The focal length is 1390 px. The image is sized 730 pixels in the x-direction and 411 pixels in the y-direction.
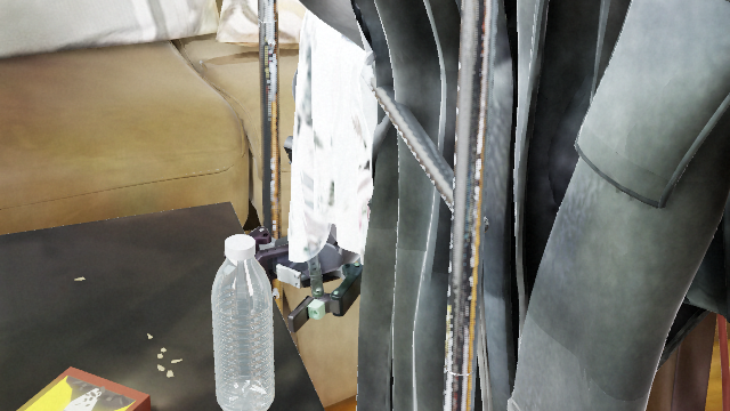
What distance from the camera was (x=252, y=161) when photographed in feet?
6.50

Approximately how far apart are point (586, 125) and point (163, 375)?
0.68 m

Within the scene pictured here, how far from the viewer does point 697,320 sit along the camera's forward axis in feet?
3.45

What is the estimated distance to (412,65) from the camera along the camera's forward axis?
1098mm

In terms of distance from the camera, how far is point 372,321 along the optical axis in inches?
50.80

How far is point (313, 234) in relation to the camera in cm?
135.4

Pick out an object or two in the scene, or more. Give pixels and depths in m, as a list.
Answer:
- clear plastic bottle (241, 282): 1.358 m
- clothes rack (471, 96): 0.916 m

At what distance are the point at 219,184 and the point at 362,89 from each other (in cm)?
64.7

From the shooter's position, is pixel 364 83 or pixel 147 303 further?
pixel 147 303

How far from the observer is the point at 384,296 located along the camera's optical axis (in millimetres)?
1274

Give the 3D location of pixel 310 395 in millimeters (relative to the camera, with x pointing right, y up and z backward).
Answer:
(-57, -201, -1477)

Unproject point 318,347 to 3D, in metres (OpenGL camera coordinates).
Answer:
(-0.070, -0.216, -2.117)

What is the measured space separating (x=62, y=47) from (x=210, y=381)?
91.8cm

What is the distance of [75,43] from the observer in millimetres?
2237

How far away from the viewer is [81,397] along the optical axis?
143.5cm

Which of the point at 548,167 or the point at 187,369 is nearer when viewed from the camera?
the point at 548,167

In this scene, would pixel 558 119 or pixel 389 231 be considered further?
pixel 389 231

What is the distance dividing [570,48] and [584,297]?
185 mm
